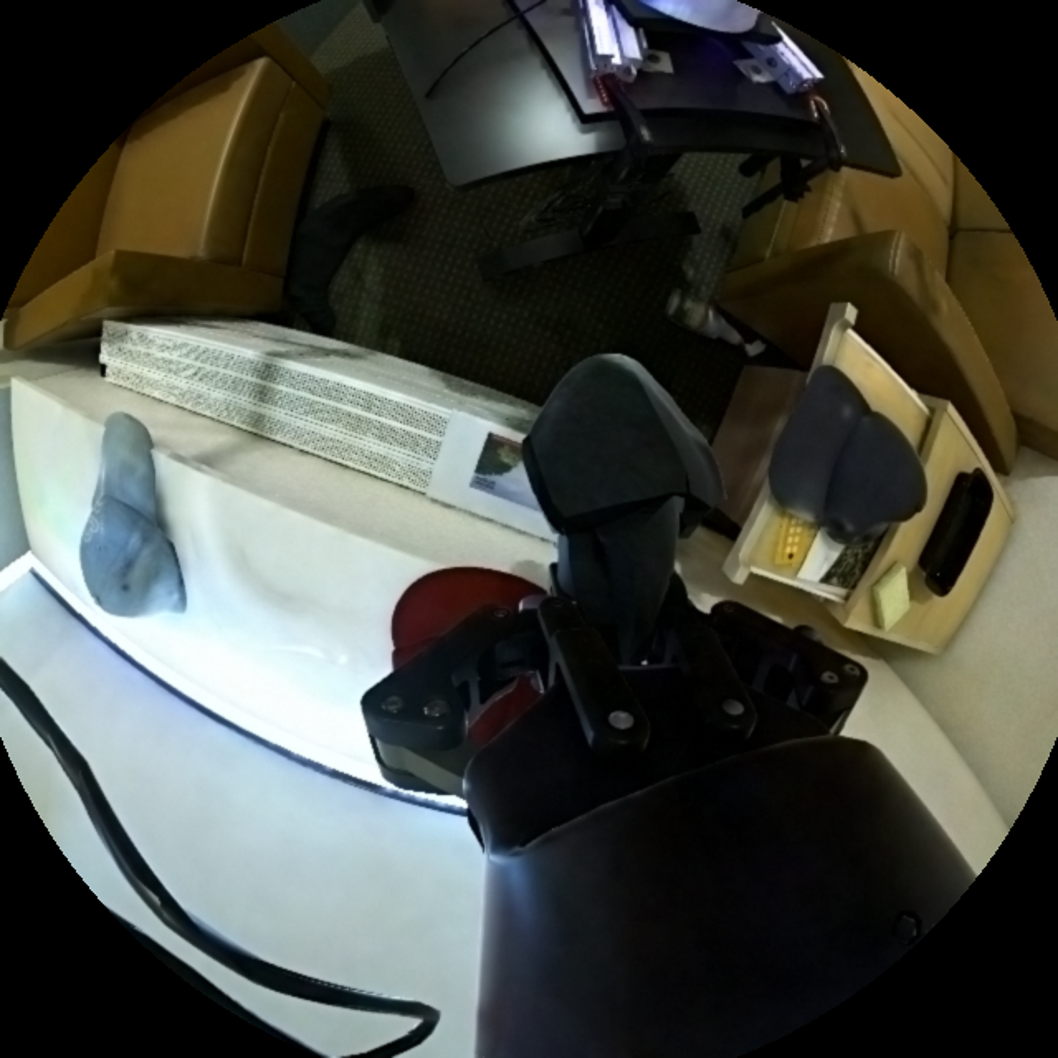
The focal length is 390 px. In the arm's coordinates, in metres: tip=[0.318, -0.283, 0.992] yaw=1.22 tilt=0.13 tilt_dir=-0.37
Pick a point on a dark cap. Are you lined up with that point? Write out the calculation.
Dark cap: pixel (843, 448)
Going straight down, the gripper lands at: (536, 397)
Offset right in the image ≈ 0.355 m
Offset up in the image ≈ 0.044 m (measured parallel to the ground, though from here the point appears below the landing spot)
Image right, in the arm's axes = (cos(yaw), sin(yaw)) = (cos(1.22), sin(1.22)) = (0.344, 0.939)
Image up, in the arm's axes = (-sin(yaw), cos(yaw)) = (-0.939, 0.344)
Move = offset right × image right + offset up × image up = 0.355 × (0.344, 0.939) + 0.044 × (-0.939, 0.344) = (0.081, 0.348) m
Goal = tip + move = (0.318, -0.283) + (0.081, 0.348) = (0.399, 0.065) m
Length of the move = √(0.081² + 0.348²) = 0.357 m
Lined up (within 0.02 m)? 0.357 ≥ 0.02, so no
